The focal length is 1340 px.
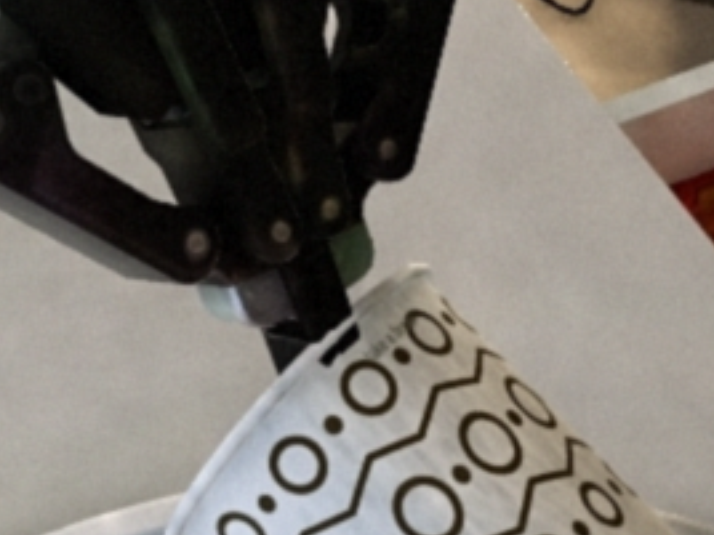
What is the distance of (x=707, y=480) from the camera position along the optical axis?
0.392 m

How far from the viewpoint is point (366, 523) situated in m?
0.270

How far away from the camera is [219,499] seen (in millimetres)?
278

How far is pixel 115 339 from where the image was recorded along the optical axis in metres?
0.430

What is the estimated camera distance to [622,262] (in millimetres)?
438

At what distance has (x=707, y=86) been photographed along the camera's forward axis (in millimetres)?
568

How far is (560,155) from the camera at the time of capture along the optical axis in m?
0.465

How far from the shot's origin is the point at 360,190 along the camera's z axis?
281 mm

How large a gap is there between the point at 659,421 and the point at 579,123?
0.118 metres

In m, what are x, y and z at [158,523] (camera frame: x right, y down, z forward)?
(-0.052, 0.067, 0.352)

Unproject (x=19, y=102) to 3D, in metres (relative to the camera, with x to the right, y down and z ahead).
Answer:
(-0.059, -0.029, 0.229)

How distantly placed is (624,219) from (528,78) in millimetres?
70

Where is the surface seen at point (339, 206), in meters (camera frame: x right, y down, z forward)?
(-0.004, -0.012, 0.271)

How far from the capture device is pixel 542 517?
0.896ft
